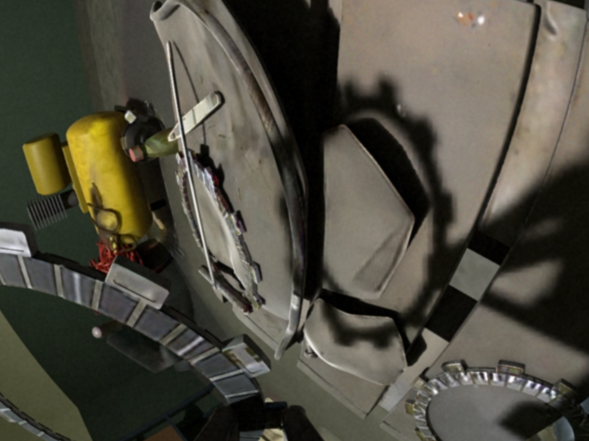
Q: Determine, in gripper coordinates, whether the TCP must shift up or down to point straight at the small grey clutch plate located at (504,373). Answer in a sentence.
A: In the gripper frame, the vertical direction toward the small grey clutch plate located at (504,373) is down.
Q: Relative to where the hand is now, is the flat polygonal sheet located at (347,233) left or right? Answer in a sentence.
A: The flat polygonal sheet located at (347,233) lies to the gripper's right.
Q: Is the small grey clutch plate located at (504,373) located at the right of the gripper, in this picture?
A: Yes
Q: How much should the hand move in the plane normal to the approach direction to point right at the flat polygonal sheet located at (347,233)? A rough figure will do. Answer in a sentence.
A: The in-plane displacement from the gripper axis to the flat polygonal sheet located at (347,233) amounts to 4cm to the right and 4cm up.
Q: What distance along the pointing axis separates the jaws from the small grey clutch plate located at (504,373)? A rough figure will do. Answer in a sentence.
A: Along where the gripper points, the separation between its tips and the small grey clutch plate located at (504,373) is 2cm.
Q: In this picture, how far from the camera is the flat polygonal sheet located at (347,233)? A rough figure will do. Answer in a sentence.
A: In this image, the depth of the flat polygonal sheet located at (347,233) is roughly 14cm.
